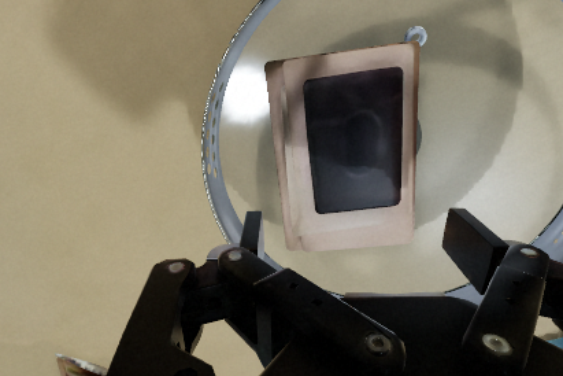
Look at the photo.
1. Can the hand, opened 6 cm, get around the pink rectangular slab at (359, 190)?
no
